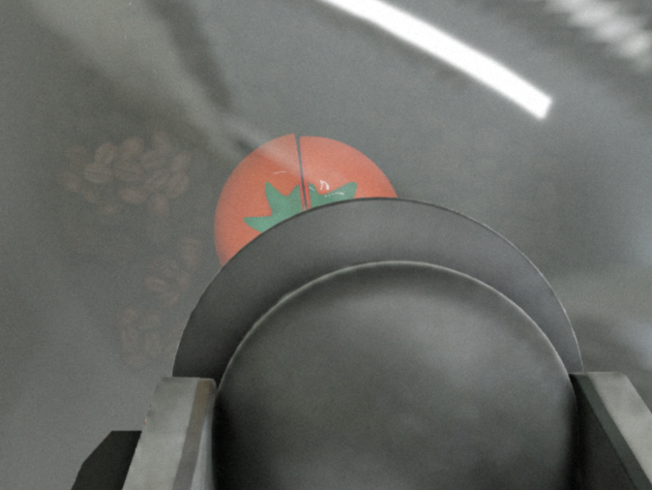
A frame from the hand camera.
Could you figure out which of the point at (226, 263) and the point at (374, 473) is farther away? The point at (226, 263).
which one is more distant the point at (288, 225) or the point at (433, 313) The point at (288, 225).
The point at (171, 479) or the point at (423, 220): which one is farther away from the camera? The point at (423, 220).
How far off is the point at (387, 448) from whoever took this picture? 3.0 inches.
Between the point at (387, 448) and the point at (226, 263), what's the distance? 1.5 inches.
Could you tell me how far apart the point at (423, 220) and the point at (288, 225) really are? 0.8 inches.
